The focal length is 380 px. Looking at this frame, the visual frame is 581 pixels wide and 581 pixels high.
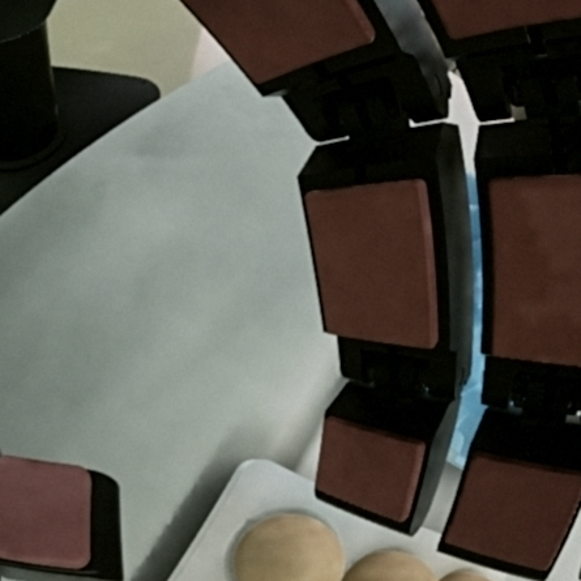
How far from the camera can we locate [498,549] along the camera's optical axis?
0.053m

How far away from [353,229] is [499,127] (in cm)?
3.2

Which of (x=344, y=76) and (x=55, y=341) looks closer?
(x=344, y=76)

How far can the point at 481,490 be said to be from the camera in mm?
58

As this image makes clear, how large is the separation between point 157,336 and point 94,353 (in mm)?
33

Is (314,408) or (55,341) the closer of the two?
(55,341)

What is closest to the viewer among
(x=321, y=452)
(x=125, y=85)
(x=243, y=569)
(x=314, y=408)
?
(x=321, y=452)

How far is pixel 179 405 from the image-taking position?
0.549 feet

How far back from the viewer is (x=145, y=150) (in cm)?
22.5

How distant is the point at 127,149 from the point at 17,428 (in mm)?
183

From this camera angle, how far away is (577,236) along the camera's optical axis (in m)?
0.043

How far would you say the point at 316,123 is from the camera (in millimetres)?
70

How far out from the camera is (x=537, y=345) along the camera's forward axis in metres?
0.052

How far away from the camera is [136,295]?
0.183 meters

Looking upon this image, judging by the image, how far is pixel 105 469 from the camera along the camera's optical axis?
142 millimetres

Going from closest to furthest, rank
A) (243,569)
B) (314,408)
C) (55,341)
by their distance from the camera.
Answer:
(243,569) → (55,341) → (314,408)

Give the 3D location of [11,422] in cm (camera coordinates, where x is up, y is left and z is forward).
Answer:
(-6.5, 12.6, 13.3)

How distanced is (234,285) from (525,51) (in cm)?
18.0

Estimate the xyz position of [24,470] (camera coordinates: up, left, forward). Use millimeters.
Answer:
(-37, 50, 54)

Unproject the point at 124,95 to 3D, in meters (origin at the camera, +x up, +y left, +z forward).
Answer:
(0.422, 0.354, 0.686)

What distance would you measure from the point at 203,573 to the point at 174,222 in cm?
18.0

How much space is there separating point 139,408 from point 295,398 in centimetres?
7.7

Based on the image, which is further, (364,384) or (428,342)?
(364,384)
